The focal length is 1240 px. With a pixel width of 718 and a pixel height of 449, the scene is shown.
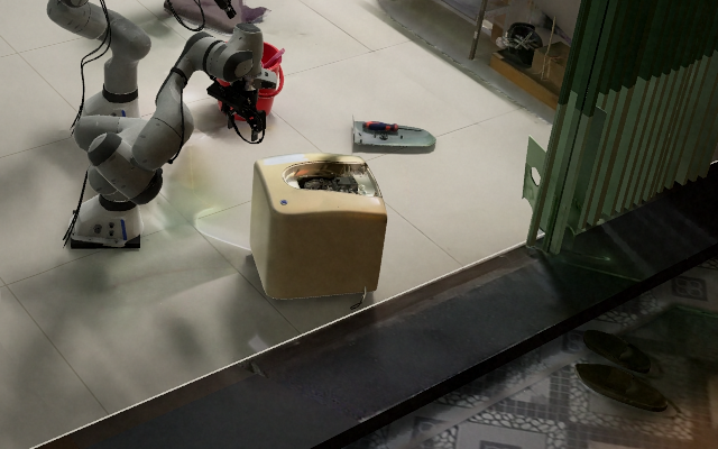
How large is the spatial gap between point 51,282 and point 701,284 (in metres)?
2.023

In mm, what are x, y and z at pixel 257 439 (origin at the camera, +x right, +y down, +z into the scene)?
(-258, 546, 3141)

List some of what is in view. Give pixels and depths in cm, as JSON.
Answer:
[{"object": "cream appliance casing", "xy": [310, 255], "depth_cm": 346.6}, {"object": "grey cover", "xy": [379, 138], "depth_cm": 433.4}]

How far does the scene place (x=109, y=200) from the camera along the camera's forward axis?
3.634m

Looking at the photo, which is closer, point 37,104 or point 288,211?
point 288,211

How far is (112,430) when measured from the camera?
3118 mm

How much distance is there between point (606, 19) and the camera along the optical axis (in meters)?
3.408

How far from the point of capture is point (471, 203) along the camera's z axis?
4076 mm

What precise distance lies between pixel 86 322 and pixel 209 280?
0.389 metres

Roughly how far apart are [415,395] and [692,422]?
2.594 ft

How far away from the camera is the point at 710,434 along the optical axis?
3411 mm

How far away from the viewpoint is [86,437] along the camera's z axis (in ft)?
10.142

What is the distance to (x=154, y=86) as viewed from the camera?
4463 mm

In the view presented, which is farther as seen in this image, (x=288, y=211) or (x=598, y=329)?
(x=598, y=329)

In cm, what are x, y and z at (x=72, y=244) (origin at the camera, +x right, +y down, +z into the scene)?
(-84.9, 5.8, 366.3)

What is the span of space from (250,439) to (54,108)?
1677 millimetres

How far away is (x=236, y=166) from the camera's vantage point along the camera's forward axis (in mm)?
4109
